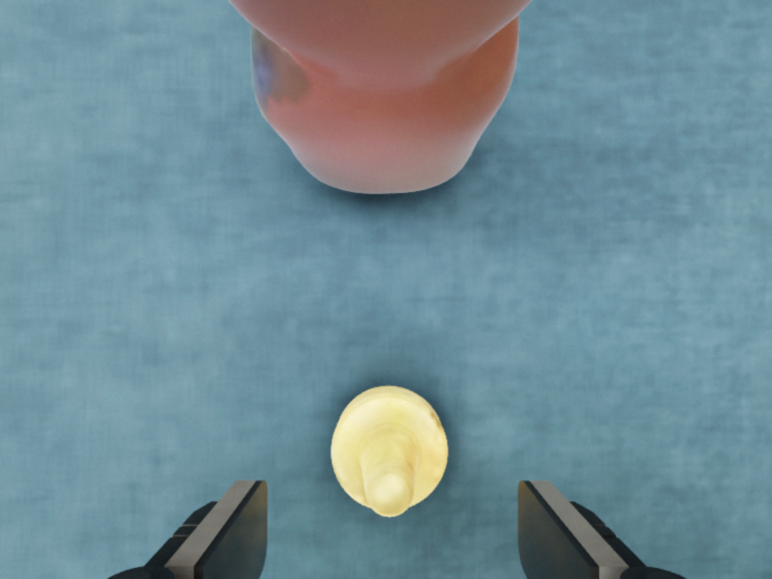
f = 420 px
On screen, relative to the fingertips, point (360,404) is higher.
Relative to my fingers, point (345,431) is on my left.
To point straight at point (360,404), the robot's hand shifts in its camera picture up.
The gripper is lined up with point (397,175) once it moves 0.1 inches right and 3.7 inches up.
